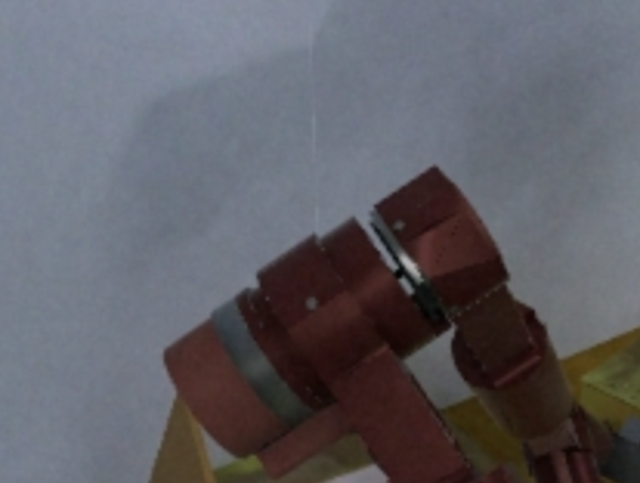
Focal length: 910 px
### What's the camera depth reading for pixel (381, 301)? Measure in centimetres. Digits only.
40.6

### Using depth, how far is pixel (412, 400) from pixel (369, 255)? Measure in centimetres. Digits only.
6.7

### Compute the depth of pixel (601, 397) in camera coordinates. Measure in centimetres. Digits only.
105.2

### how far away is pixel (585, 469) from the camera in this shot
Measure in centimetres. Digits only.
68.7

### Do you think pixel (582, 459) or pixel (369, 255) is closer to the camera?
pixel (369, 255)

### If I drew a straight line from pixel (381, 301) to pixel (341, 314), how long would it be? Measure in centimetres. Digits only.
1.9

### Quick one: depth of pixel (412, 400)? Measure in centimetres. Digits only.
40.0

